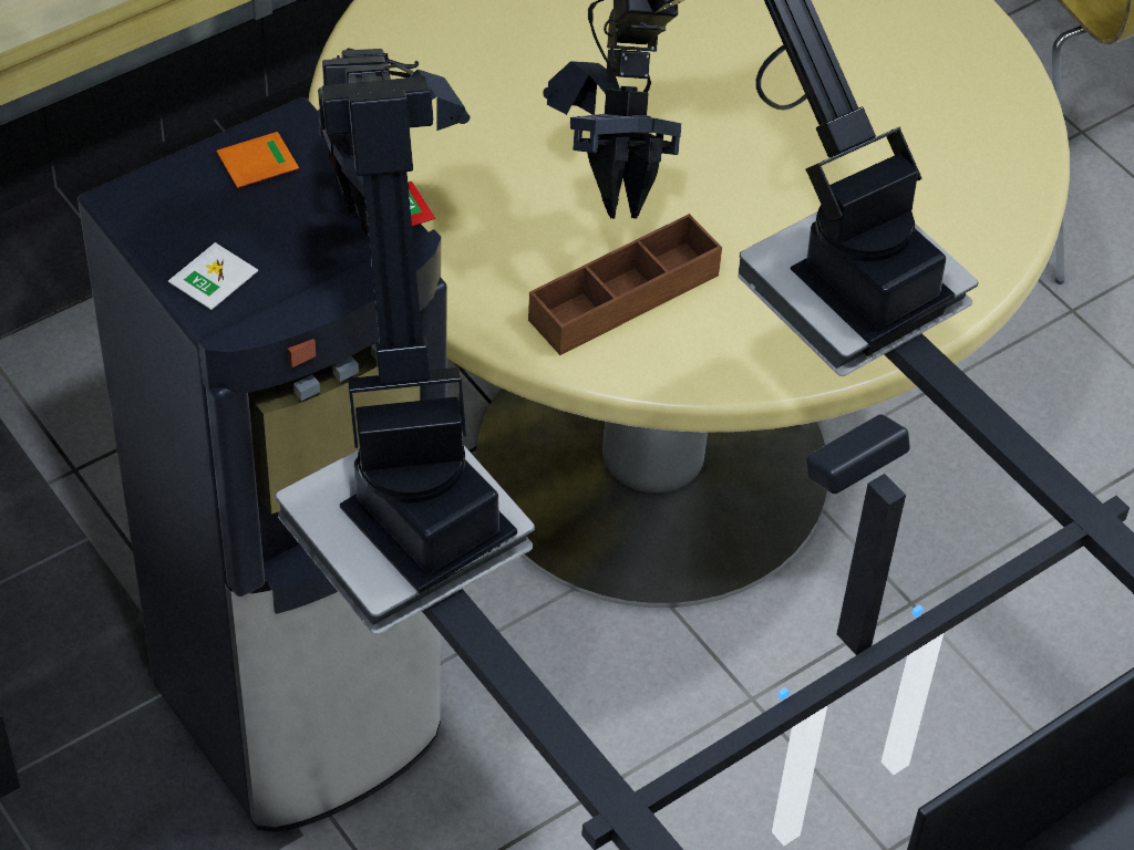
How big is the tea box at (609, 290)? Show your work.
True size ≈ 25.3 cm
Endpoints: (534, 328), (714, 238)
Size in pixels = √((714 − 534)² + (328 − 238)²) = 201 px
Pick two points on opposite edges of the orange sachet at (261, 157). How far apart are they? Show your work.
True size ≈ 7.5 cm
Endpoints: (226, 169), (288, 149)
Size in pixels = √((288 − 226)² + (169 − 149)²) = 65 px
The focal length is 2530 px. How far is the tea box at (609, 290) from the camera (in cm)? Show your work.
Distance from the camera = focal length × true size ÷ size in pixels = 2530 × 25.3 ÷ 201 = 318.5 cm
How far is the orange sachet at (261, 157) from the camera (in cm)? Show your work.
Distance from the camera = focal length × true size ÷ size in pixels = 2530 × 7.5 ÷ 65 = 291.9 cm
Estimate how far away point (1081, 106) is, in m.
4.420
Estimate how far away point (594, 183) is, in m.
3.223
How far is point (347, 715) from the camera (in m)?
3.300
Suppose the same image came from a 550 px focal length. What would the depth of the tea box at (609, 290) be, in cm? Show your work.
Distance from the camera = focal length × true size ÷ size in pixels = 550 × 25.3 ÷ 201 = 69.2 cm
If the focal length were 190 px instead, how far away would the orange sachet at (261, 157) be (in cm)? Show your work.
Distance from the camera = focal length × true size ÷ size in pixels = 190 × 7.5 ÷ 65 = 21.9 cm
